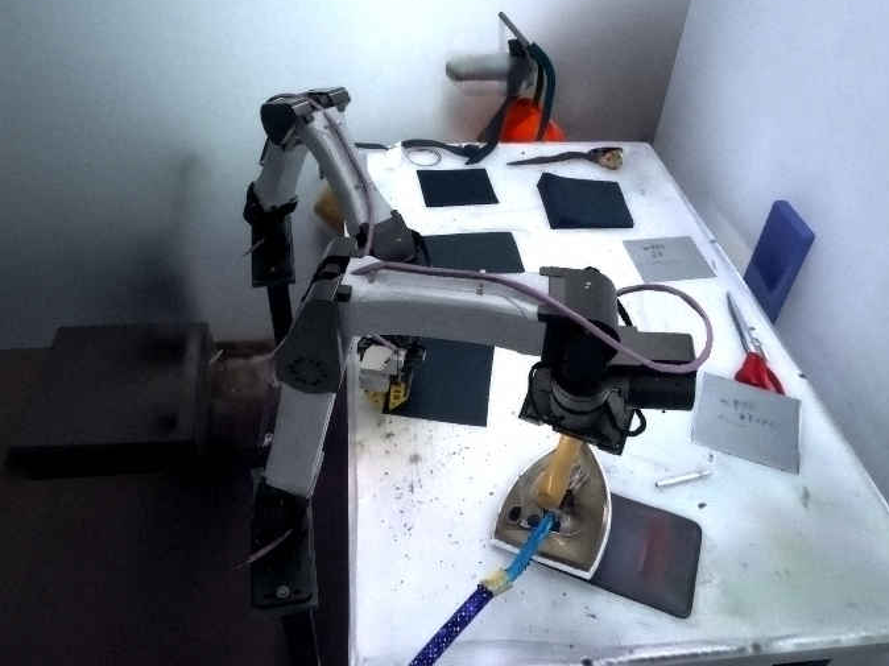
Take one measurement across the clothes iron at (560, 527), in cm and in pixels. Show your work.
True size ≈ 14.2 cm
Opposite edges: (499, 507), (606, 542)
Apparent size = √((606 - 499)² + (542 - 507)²) = 113 px
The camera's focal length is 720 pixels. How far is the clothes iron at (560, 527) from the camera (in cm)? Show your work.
Depth = focal length · true size / apparent size = 720 · 14.2 / 113 = 90.5 cm
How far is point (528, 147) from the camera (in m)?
1.74
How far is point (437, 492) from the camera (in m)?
1.00
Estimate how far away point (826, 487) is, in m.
1.03
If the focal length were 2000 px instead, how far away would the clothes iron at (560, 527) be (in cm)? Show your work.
Depth = focal length · true size / apparent size = 2000 · 14.2 / 113 = 251.3 cm
